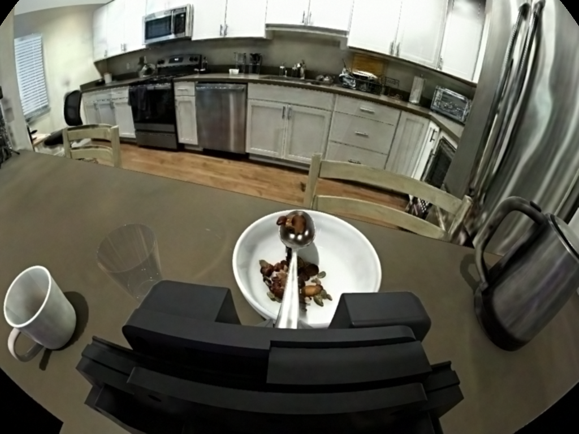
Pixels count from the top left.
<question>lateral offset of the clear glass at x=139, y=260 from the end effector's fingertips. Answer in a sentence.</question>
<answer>Measured left/right from the fingertips, the clear glass at x=139, y=260 sits 19.2 cm left.</answer>
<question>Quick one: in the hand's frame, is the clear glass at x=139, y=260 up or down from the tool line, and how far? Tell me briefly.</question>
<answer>Move 3.1 cm down.</answer>
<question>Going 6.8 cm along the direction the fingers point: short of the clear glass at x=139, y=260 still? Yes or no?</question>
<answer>Yes.</answer>
